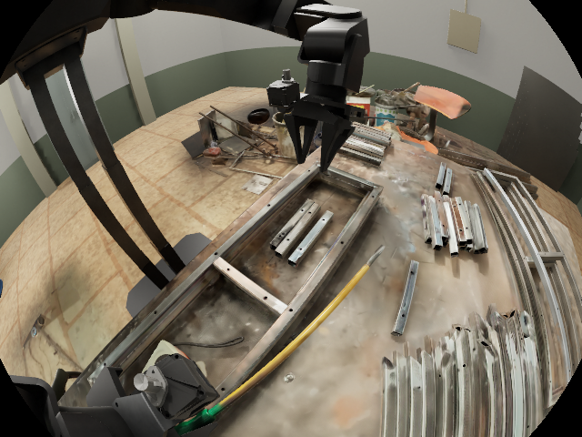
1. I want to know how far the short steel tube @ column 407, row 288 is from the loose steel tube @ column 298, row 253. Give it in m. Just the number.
0.178
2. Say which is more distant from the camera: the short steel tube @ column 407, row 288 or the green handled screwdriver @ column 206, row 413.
short steel tube
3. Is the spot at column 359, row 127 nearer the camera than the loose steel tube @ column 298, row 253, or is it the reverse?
loose steel tube @ column 298, row 253
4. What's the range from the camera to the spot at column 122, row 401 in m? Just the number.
0.072
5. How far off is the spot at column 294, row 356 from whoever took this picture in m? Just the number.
0.250
